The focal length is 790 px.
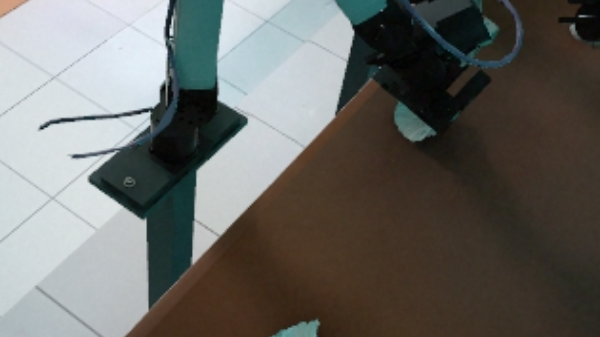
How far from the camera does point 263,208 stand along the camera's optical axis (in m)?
1.053

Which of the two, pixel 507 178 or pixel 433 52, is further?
pixel 507 178

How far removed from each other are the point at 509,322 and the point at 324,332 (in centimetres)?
23.2

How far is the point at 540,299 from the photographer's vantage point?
1.020 metres

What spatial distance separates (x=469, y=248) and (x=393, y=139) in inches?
7.96

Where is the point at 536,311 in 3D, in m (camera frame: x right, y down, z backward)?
(0.294, 0.178, -1.008)

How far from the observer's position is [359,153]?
1139mm

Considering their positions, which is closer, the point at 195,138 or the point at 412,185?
the point at 195,138

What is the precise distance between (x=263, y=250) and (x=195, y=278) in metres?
0.097

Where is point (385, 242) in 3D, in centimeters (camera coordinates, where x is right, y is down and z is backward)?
(11.2, 9.7, -104.4)

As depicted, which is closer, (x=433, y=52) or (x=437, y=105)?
(x=433, y=52)

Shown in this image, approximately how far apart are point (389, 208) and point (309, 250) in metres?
0.136

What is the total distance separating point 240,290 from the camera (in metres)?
0.969

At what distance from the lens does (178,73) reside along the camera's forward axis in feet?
3.023

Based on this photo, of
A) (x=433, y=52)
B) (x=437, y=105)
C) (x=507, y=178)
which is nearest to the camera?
(x=433, y=52)

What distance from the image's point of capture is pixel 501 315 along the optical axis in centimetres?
99.8

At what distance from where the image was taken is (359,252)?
1029 millimetres

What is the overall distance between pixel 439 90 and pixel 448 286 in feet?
0.834

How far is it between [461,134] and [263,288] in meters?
0.410

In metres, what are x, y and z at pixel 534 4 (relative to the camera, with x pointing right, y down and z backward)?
(0.418, -0.293, -1.424)

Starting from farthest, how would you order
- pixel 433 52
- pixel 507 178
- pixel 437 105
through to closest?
pixel 507 178 > pixel 437 105 > pixel 433 52

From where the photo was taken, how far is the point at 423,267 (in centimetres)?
102.7

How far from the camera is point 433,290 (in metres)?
1.007
